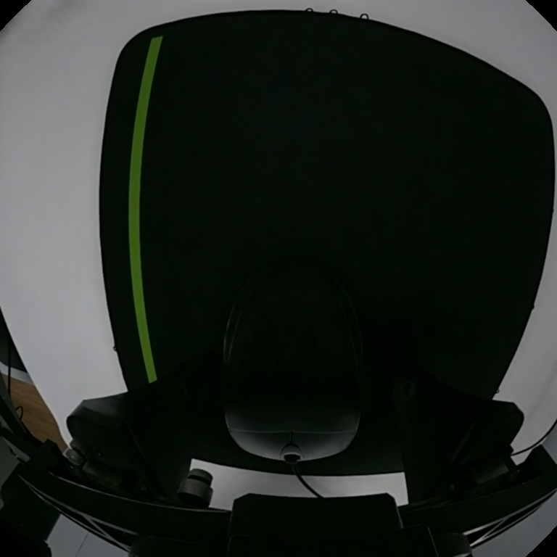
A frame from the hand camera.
Query: What's the distance from my viewpoint to the black mouse at (266,376), in cm?
Result: about 7.7 centimetres
Query: How far off is the point at (372,343) from whoever took this picture, in cm?
Result: about 11.3 centimetres
Query: Camera distance of the point at (230,436), in cm?
Result: about 14.0 centimetres
Query: How far do you reckon the point at (230,436) is from the black mouse at (266,376), in cm?
Result: about 9.7 centimetres
Query: Compare the point at (547,349) with the point at (468,167): which one is closer to the camera?
Result: the point at (468,167)
